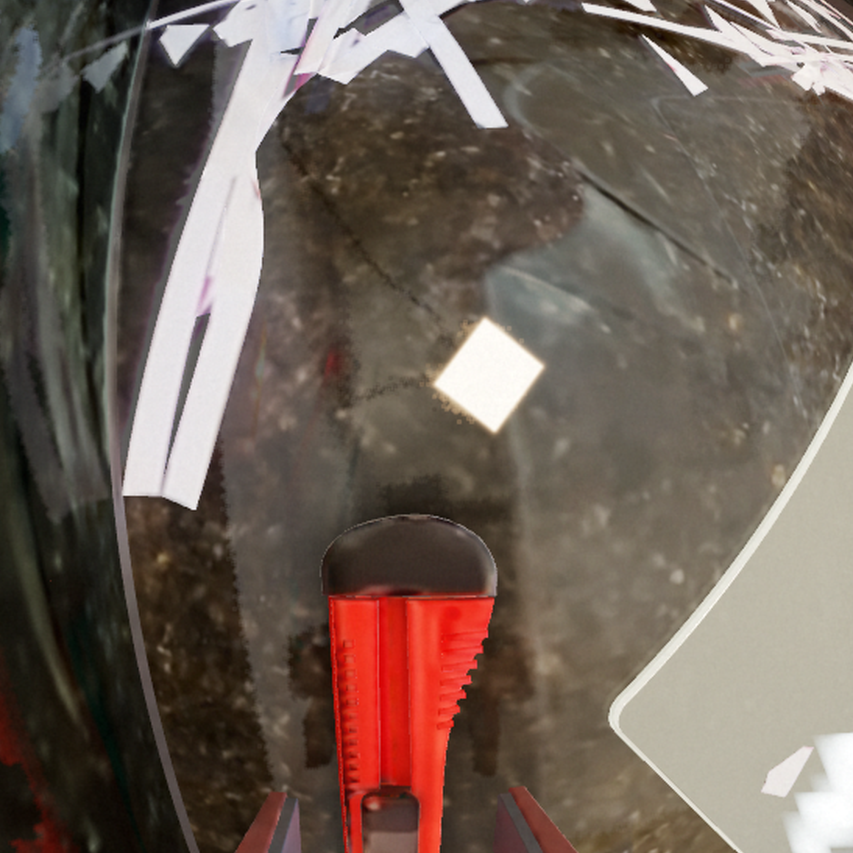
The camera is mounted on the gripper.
How far must the fingertips go to be at pixel (250, 203)?
(a) 8.1 centimeters
(b) 12.2 centimeters
(c) 18.5 centimeters
Answer:
c
How far must the fingertips go to be at pixel (144, 401)?
(a) 28.8 centimeters
(b) 60.2 centimeters
(c) 13.8 centimeters
Answer:
c
